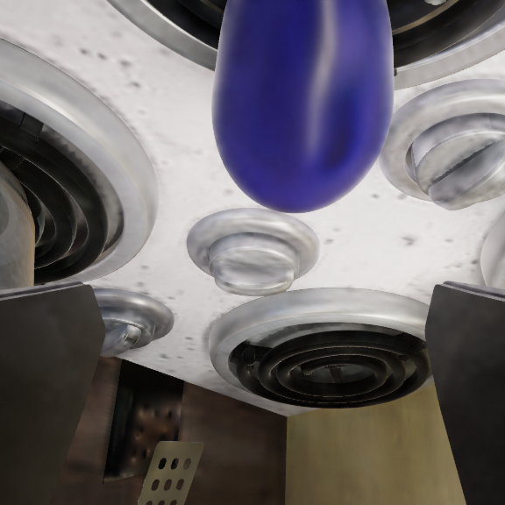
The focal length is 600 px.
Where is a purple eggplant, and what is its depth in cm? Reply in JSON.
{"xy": [281, 115], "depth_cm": 11.1}
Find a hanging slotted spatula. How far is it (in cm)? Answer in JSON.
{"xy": [180, 495], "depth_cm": 28.5}
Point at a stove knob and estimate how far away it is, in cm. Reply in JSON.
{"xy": [456, 159], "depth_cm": 18.5}
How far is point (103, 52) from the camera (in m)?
0.17
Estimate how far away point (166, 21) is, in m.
0.14
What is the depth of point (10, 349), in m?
0.07
